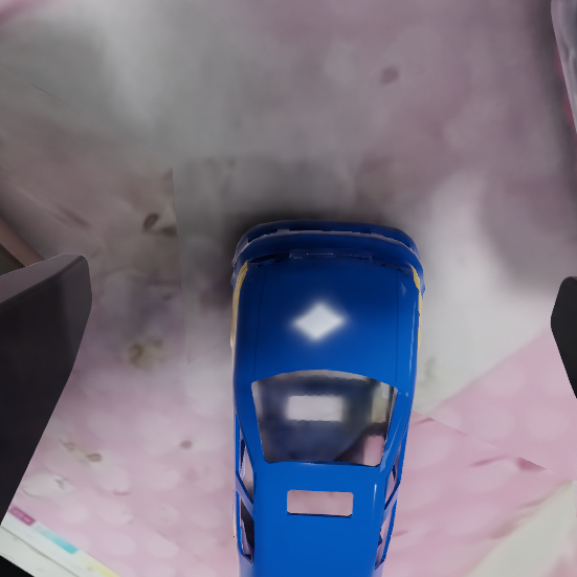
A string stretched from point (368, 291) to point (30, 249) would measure nine centimetres.
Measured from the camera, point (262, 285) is fifteen centimetres away.
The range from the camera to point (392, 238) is sixteen centimetres.
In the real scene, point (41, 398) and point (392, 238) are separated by ten centimetres, point to point.
